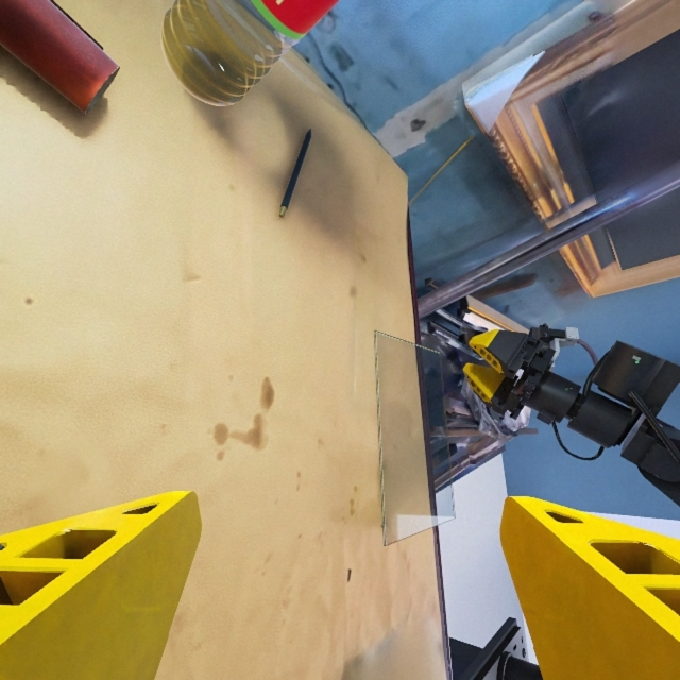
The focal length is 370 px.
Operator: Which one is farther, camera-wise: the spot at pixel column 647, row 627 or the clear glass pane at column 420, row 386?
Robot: My answer is the clear glass pane at column 420, row 386.
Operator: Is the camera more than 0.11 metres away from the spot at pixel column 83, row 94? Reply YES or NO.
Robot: YES
